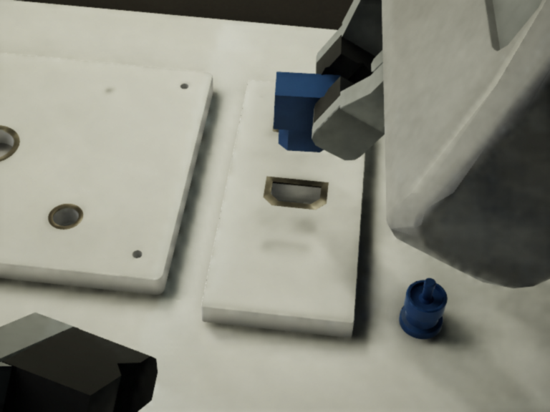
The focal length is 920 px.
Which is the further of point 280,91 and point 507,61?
point 280,91

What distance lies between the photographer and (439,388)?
291mm

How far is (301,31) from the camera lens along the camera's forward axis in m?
0.416

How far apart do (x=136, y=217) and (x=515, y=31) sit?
17.1cm

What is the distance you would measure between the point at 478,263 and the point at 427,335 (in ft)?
0.353

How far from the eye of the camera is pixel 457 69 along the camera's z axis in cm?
20.2

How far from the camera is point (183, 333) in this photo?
0.303 m

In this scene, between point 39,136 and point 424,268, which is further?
point 39,136

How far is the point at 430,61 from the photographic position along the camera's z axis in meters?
0.214

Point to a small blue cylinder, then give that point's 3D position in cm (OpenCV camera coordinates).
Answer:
[420, 323], at (4.8, 3.9, 30.0)

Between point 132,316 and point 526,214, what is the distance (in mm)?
159

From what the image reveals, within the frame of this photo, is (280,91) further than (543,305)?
No

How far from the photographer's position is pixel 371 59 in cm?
29.9

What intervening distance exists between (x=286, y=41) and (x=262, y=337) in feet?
0.524

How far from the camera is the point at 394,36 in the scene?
0.777 feet

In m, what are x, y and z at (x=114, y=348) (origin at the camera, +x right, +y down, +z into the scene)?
(-0.017, 0.015, 0.096)

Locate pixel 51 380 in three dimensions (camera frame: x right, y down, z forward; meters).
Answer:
(-0.021, 0.016, 0.085)

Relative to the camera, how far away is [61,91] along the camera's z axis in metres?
0.371
